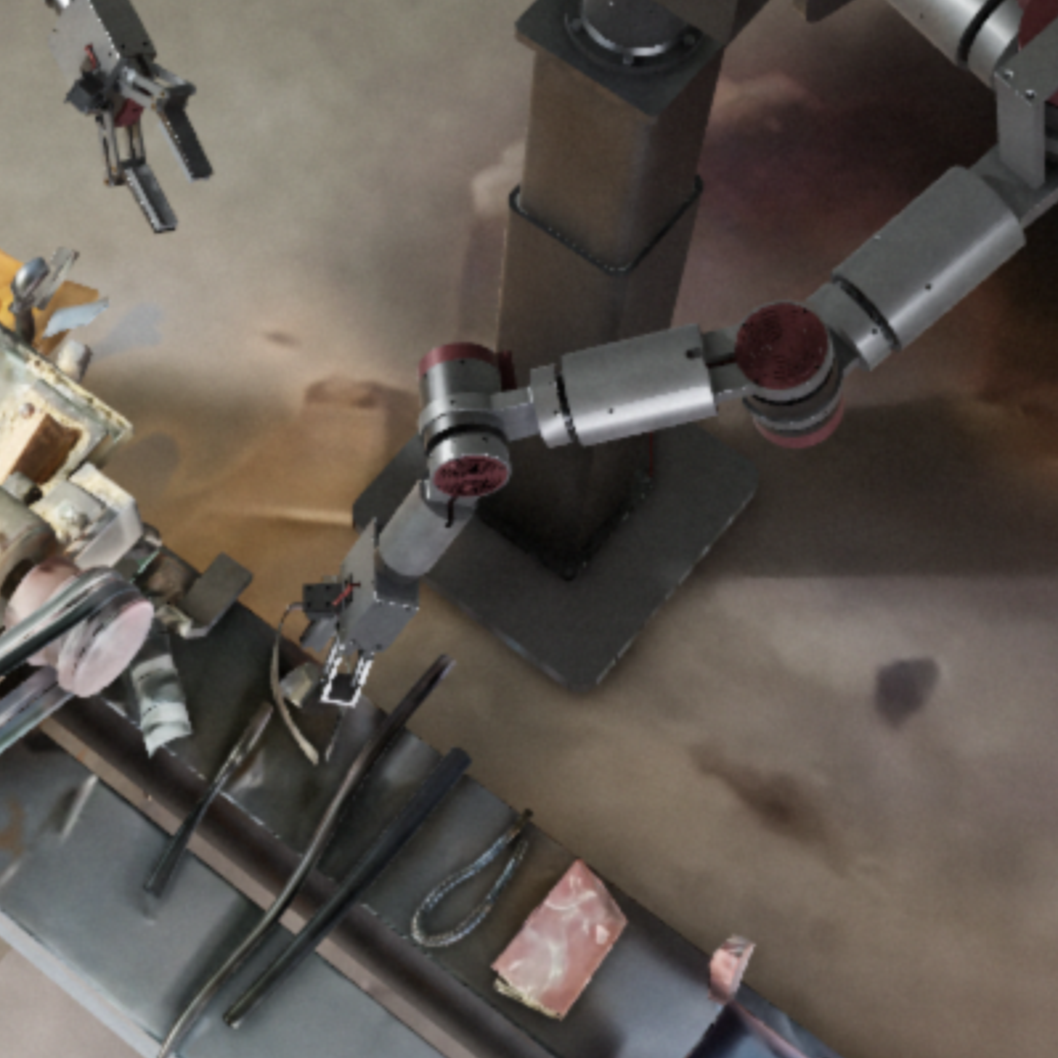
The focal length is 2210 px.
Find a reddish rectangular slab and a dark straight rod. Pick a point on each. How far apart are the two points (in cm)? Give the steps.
Reddish rectangular slab: at (550, 982), depth ≈ 191.8 cm
Dark straight rod: at (269, 982), depth ≈ 192.0 cm
Gap across the image ≈ 24.3 cm
Depth gap = 192.0 - 191.8 = 0.2 cm
Distance = √(gap across the image² + depth gap²) = √(24.3² + 0.2²) = 24.3 cm
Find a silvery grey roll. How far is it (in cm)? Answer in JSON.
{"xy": [147, 680], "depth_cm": 201.1}
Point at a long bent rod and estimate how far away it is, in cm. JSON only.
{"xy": [213, 982], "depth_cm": 192.8}
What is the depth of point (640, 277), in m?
2.38
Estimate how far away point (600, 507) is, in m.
2.97
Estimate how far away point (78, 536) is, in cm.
178.3
